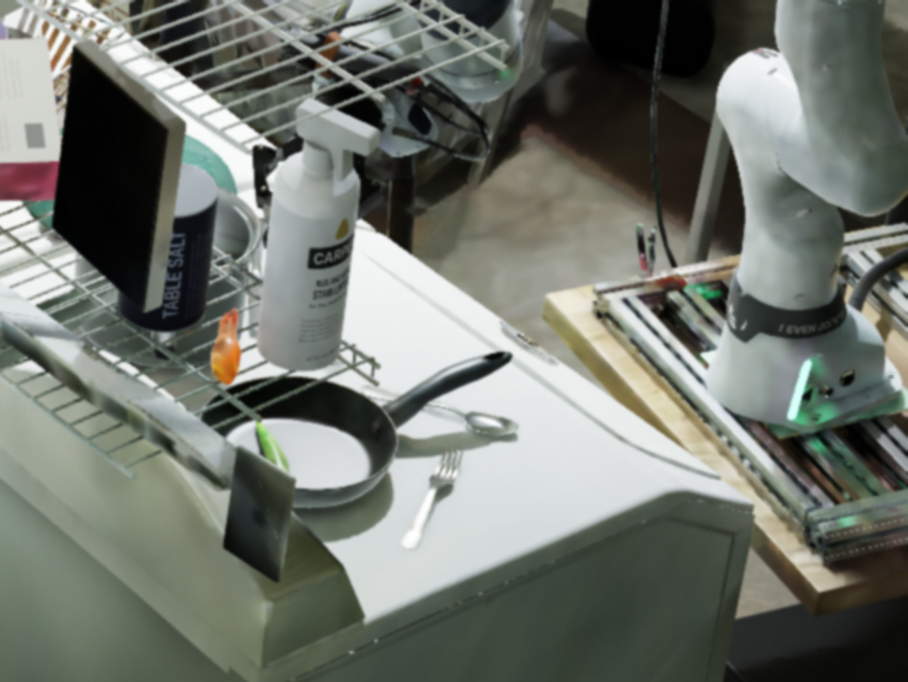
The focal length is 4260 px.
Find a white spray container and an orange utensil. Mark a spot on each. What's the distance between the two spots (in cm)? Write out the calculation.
White spray container: pixel (302, 252), depth ≈ 386.0 cm
Orange utensil: pixel (228, 351), depth ≈ 392.7 cm
Gap across the image ≈ 11.2 cm
Depth gap = 392.7 − 386.0 = 6.7 cm
Distance = √(gap across the image² + depth gap²) = √(11.2² + 6.7²) = 13.1 cm
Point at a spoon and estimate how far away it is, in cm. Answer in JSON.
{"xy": [485, 419], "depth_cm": 443.8}
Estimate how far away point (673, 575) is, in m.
4.459
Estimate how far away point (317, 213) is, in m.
3.835
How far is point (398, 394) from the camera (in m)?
4.457
